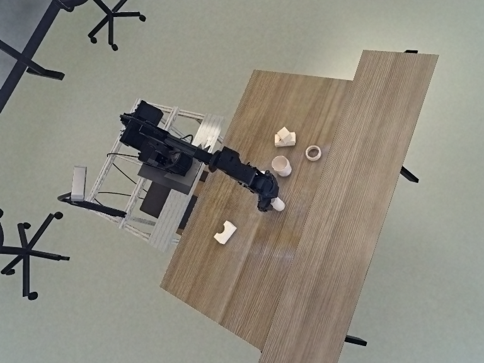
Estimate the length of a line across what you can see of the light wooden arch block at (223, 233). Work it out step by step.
Actual size ≈ 6.4 cm
Endpoints: (218, 241), (232, 223)
Size in pixels = sqrt((232 - 218)^2 + (241 - 223)^2) = 23 px
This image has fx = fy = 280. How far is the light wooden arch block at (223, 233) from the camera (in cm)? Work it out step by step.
Depth = focal length * actual size / size in pixels = 280 * 6.4 / 23 = 77.9 cm
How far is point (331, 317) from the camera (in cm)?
57.0
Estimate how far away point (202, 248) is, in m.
0.88
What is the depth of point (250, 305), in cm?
76.9
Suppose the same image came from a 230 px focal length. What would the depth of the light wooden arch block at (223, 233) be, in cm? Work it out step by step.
Depth = focal length * actual size / size in pixels = 230 * 6.4 / 23 = 64.0 cm
